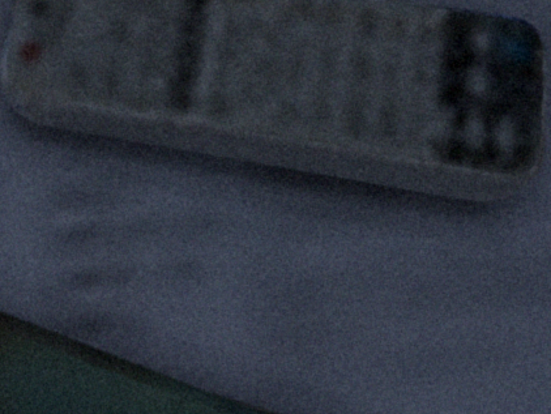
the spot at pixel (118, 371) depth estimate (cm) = 22.9
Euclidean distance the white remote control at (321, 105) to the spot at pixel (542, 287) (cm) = 8.0
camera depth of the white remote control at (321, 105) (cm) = 26.3
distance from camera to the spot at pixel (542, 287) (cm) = 28.2
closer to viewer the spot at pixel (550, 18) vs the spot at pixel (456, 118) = spot at pixel (456, 118)
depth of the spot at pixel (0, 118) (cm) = 27.6
